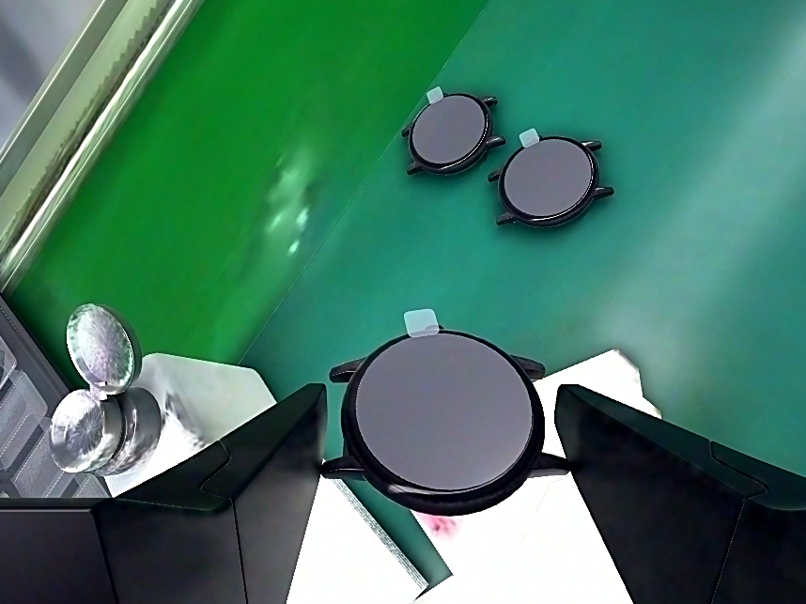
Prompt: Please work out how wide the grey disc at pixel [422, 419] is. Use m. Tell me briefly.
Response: Side to side, the width of the grey disc at pixel [422, 419] is about 0.038 m.

